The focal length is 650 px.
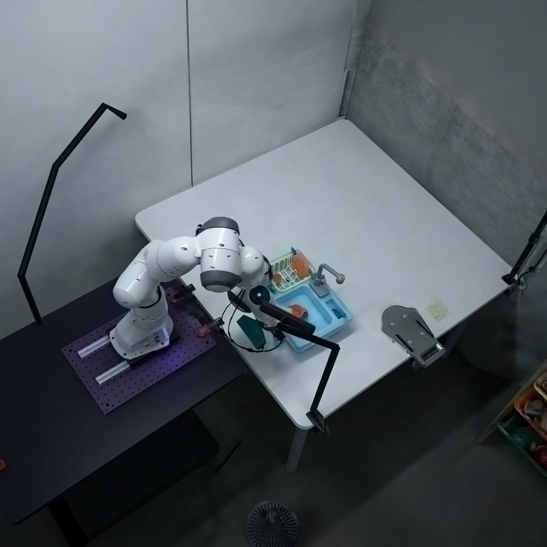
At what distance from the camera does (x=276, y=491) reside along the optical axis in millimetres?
2922

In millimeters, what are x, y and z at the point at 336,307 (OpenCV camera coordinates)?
(245, 135, 2547)

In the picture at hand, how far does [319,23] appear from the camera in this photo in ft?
8.893

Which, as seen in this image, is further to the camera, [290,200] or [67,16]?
[290,200]

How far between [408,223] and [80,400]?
1598 mm

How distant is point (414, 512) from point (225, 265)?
173.6cm

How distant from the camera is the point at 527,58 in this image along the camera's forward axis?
2.309m

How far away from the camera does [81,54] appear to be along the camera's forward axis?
2107mm

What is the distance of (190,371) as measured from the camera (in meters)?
2.296

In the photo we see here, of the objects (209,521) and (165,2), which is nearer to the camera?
(165,2)

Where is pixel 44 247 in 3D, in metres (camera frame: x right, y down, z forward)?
(-0.930, -0.107, 2.643)

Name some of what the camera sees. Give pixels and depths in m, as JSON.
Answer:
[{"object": "yellow-green drying rack", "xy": [307, 277], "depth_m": 2.581}, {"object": "grey faucet", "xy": [319, 289], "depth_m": 2.542}, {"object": "grey metal plate", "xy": [403, 321], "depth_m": 2.601}]

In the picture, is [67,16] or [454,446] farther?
[454,446]

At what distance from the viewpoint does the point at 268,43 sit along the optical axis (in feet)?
8.554

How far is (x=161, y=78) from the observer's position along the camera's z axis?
7.839 ft

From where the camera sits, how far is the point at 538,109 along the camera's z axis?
7.759ft

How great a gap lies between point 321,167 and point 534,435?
1.571 metres

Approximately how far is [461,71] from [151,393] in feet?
5.626
